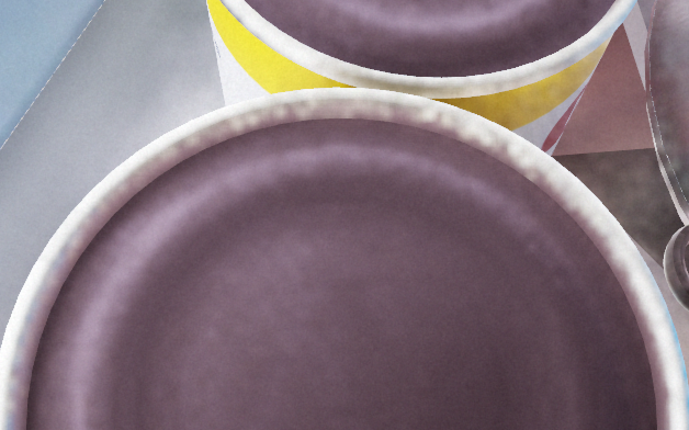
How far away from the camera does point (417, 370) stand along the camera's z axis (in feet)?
0.299

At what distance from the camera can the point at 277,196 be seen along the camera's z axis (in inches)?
3.94

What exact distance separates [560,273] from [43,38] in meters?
0.116

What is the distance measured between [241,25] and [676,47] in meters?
0.351

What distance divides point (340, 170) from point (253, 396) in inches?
1.16

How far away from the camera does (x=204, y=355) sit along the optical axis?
9.2 centimetres

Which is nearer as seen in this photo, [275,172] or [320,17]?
[275,172]

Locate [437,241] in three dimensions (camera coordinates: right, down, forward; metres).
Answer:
(0.011, 0.003, 0.099)

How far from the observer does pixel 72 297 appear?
9.4cm

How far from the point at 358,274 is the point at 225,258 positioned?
1.6 cm

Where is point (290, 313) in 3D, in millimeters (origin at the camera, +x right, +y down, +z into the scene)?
(-6, 11, 94)

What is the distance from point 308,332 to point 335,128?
27 millimetres

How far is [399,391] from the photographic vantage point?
90mm

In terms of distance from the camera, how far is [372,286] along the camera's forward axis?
0.313 feet

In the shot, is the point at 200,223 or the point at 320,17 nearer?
the point at 200,223

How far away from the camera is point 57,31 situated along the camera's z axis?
16.7cm

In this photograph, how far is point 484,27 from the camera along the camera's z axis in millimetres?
123

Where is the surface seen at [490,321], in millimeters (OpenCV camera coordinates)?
(17, 12, 94)

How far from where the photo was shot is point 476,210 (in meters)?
0.100
